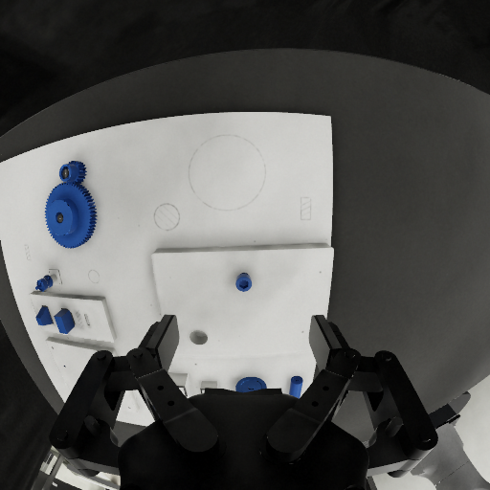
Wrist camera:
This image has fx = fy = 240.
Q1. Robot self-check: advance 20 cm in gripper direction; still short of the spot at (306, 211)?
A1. no

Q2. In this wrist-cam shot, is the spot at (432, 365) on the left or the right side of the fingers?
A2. right

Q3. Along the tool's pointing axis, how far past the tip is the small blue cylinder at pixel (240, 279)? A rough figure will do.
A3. 3 cm

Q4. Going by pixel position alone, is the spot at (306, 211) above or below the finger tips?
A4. above

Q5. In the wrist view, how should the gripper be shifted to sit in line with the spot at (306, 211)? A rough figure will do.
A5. 5 cm to the right and 7 cm up

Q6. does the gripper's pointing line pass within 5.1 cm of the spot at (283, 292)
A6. yes

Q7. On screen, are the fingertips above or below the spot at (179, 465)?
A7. above

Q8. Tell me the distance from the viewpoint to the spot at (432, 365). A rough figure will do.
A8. 26 cm

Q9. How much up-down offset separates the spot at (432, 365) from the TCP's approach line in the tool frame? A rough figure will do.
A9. 16 cm down

